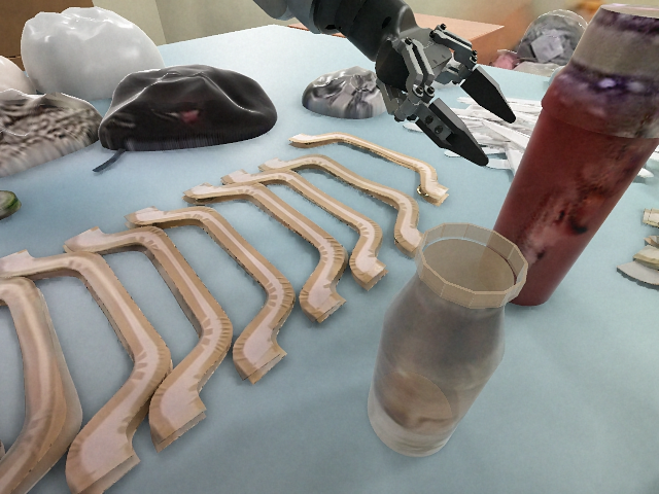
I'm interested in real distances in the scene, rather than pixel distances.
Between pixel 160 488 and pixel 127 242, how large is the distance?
10.00 inches

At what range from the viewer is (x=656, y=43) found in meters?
0.195

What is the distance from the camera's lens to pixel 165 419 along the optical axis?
0.245 m

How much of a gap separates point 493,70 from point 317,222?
80.8 cm

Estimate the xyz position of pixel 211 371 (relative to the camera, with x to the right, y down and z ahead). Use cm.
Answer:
(-9.4, 9.9, 28.0)

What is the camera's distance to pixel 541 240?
288 mm

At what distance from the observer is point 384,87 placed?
0.273m

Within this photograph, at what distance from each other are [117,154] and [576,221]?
0.590 metres

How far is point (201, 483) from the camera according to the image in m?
0.225

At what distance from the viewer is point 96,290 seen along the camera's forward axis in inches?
13.18

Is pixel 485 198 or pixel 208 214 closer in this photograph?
pixel 208 214

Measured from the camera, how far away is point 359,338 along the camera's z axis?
308mm

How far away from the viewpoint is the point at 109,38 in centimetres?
70.3

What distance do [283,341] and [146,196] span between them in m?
0.298

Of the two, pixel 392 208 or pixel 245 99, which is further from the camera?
pixel 245 99

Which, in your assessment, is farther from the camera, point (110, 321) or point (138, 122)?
point (138, 122)

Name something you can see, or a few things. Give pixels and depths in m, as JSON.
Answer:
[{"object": "translucent bottle", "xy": [451, 324], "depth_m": 0.156}, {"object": "black cloth", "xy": [210, 113], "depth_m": 0.561}, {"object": "handle", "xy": [367, 274], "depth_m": 0.352}, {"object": "red cylinder", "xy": [587, 181], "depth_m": 0.247}]

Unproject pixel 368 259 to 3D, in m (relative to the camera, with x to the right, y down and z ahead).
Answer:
(0.040, 0.013, 0.367)
